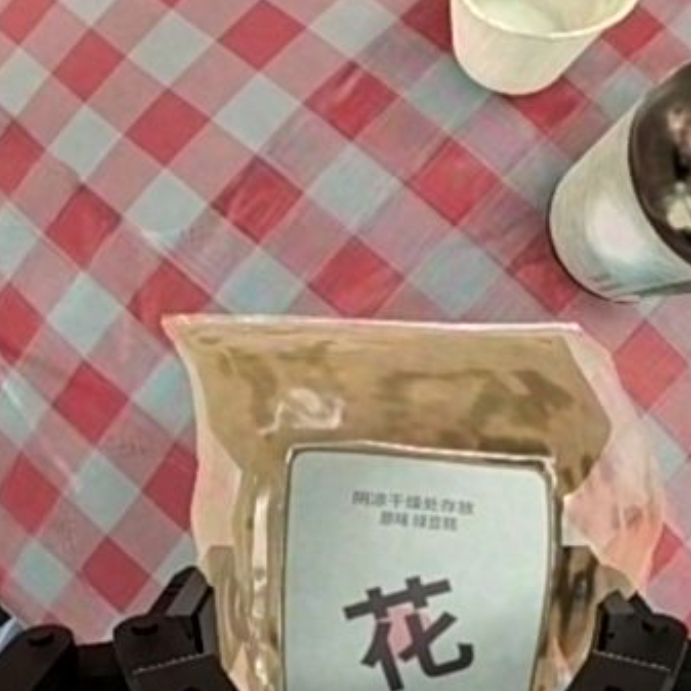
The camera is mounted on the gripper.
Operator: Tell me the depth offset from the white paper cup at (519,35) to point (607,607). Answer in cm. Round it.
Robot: about -10 cm
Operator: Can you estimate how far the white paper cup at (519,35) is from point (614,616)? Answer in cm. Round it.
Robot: about 19 cm
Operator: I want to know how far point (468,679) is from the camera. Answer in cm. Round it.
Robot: about 11 cm
